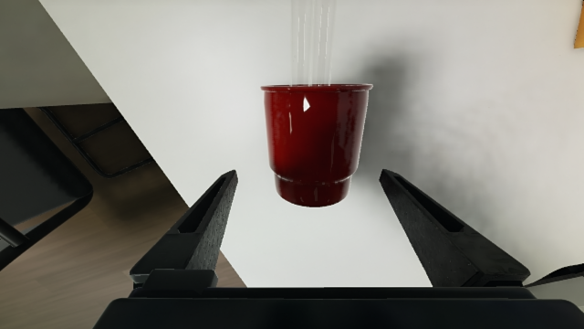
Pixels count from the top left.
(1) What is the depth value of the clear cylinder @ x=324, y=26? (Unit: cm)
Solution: 14.0 cm
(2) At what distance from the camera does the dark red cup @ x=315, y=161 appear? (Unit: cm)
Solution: 12.2 cm
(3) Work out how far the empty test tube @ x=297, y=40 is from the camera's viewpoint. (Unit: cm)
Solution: 14.3 cm
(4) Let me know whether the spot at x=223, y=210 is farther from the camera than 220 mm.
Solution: no
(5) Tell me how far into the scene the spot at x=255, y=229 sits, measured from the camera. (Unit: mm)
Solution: 244 mm
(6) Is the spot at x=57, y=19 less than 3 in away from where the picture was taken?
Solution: no
